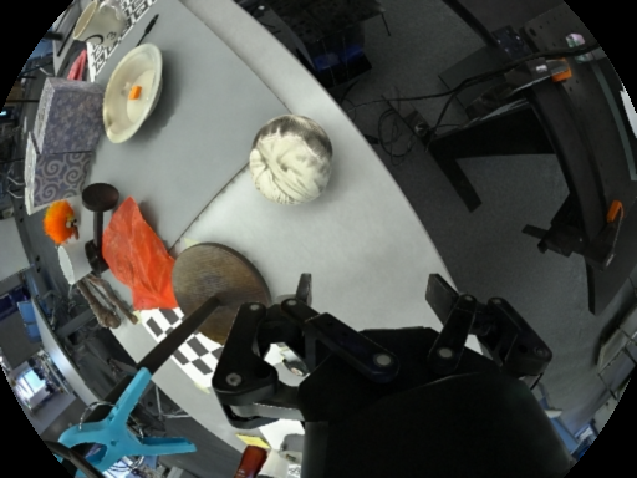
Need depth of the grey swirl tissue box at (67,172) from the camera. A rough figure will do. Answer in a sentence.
It's roughly 10 inches from the lens.
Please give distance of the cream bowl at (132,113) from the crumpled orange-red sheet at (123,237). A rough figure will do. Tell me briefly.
~8 inches
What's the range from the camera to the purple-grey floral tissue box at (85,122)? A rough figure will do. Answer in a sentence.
The depth is 9 inches.
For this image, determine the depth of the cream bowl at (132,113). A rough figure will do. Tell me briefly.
Somewhere near 10 inches.
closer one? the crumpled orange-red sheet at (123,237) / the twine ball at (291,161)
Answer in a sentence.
The twine ball sits closer.
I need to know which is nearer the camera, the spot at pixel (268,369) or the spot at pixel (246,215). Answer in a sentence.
It's the spot at pixel (268,369).
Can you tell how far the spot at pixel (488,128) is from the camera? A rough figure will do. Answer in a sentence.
Its depth is about 15 inches.
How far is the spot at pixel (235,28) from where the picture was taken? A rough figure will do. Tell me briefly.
Approximately 8 inches.
